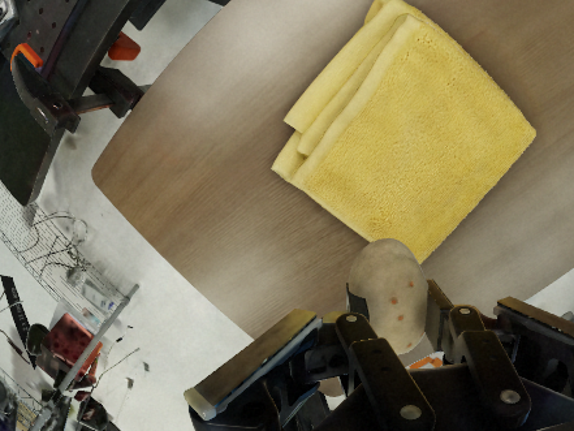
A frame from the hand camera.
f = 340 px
Q1. How far are the fingers' ends from the yellow towel at <434, 147> (m)? Digits only.
A1. 0.155

